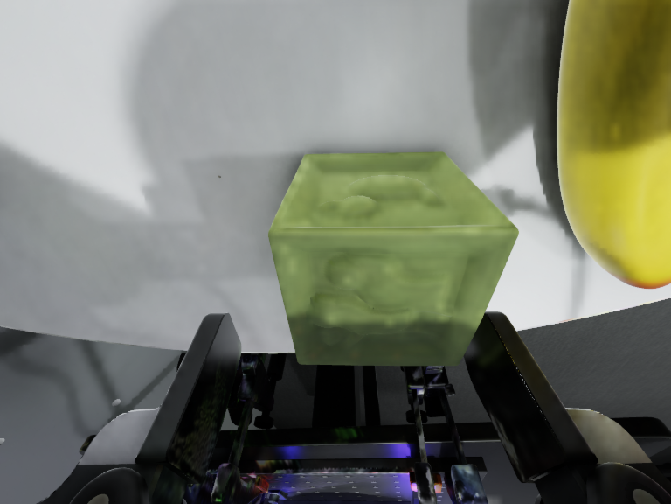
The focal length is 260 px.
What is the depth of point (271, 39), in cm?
7.8
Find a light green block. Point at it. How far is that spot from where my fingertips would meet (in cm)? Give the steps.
Where the fingertips would meet: at (352, 306), depth: about 9.5 cm
Light green block: at (384, 227), depth: about 5.7 cm
Ahead = object depth - fingertip depth = 5.7 - 9.5 = -3.8 cm
Right of the fingertips: about 0.4 cm
Down from the fingertips: about -2.5 cm
Straight-line distance = sqrt(ahead^2 + right^2 + down^2) = sqrt((-3.8)^2 + 0.4^2 + (-2.5)^2) = 4.6 cm
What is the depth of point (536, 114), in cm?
8.8
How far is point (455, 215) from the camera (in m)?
0.066
